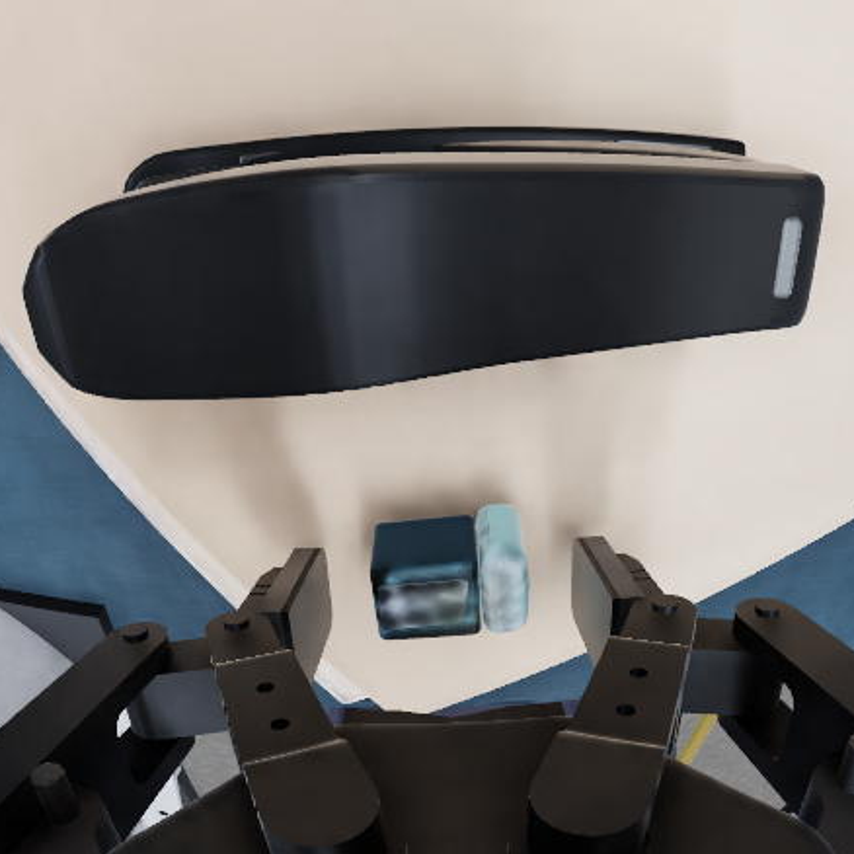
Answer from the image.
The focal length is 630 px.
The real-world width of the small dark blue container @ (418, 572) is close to 2.5 cm.
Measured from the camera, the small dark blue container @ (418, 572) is 13.7 cm away.
